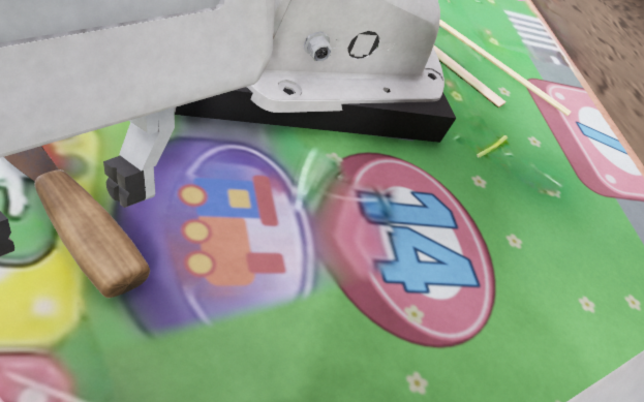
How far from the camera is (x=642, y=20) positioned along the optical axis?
0.831 meters

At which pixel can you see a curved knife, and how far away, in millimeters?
(90,220), 298 millimeters

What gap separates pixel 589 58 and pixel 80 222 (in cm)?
60.3

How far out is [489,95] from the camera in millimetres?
536

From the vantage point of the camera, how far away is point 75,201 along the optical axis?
0.304 metres

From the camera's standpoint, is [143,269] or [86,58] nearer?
[86,58]

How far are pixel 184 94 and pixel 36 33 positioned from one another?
0.213 ft

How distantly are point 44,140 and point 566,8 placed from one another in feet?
2.358

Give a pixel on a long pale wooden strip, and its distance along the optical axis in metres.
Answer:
(454, 32), 0.594 metres

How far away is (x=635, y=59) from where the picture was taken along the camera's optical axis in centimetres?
73.2

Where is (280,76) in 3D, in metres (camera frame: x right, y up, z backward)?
(-0.028, 0.083, -0.403)

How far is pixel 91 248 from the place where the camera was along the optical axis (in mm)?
288

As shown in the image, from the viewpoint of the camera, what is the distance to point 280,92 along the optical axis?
15.45 inches

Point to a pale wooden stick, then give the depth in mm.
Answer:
(442, 57), 552 mm

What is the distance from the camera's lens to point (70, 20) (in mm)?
206

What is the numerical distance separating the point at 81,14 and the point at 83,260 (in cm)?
12.5

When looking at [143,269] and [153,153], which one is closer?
[153,153]

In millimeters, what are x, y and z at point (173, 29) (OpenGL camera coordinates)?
(-58, 67, -235)

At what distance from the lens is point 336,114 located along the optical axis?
420 millimetres

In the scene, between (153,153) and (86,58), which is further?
(153,153)
